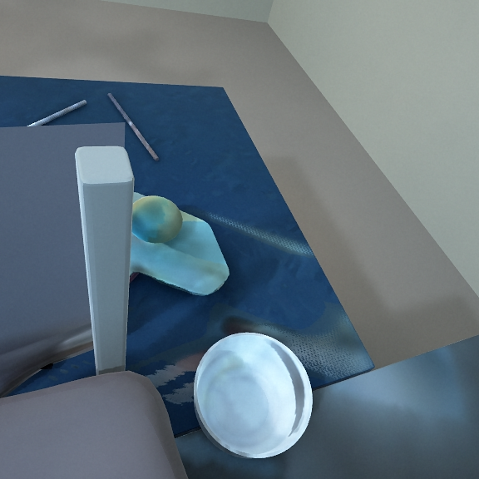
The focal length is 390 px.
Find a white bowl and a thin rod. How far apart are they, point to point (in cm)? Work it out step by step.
White bowl: pixel (239, 405), depth ≈ 44.1 cm
Thin rod: pixel (135, 130), depth ≈ 69.2 cm
Difference across the image ≈ 42.9 cm
Depth difference = 69.2 − 44.1 = 25.1 cm
Straight-line distance = √(difference across the image² + depth difference²) = √(42.9² + 25.1²) = 49.7 cm
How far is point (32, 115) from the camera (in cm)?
65.4
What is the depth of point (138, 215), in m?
0.48
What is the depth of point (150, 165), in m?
0.65
